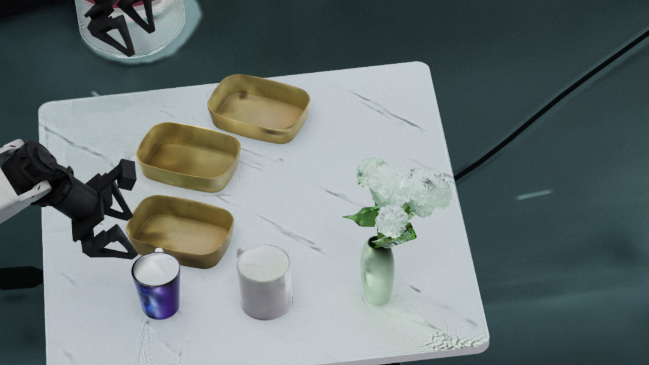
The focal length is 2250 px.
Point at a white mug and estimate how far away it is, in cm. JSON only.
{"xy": [257, 271], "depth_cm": 363.3}
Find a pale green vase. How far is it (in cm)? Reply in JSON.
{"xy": [377, 276], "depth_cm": 355.2}
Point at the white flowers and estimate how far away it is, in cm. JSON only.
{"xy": [401, 190], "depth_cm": 340.2}
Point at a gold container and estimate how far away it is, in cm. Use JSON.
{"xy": [273, 113], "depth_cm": 395.2}
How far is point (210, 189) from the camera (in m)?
3.809
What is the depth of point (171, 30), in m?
5.203
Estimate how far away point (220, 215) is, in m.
3.741
